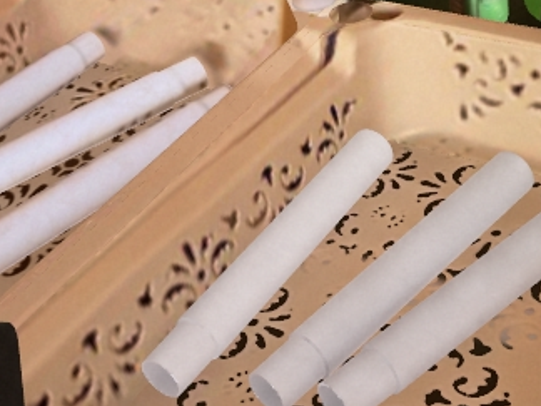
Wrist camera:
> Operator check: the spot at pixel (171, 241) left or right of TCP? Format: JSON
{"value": "left"}
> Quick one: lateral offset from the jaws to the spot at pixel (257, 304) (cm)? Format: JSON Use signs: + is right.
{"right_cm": -4.2}
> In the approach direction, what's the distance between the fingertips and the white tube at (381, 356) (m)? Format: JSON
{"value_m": 0.234}
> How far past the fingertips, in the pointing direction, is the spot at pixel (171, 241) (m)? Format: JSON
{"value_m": 0.276}
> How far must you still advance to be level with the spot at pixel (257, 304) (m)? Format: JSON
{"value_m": 0.274}
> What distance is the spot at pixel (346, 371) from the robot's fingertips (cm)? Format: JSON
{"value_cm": 26.1}
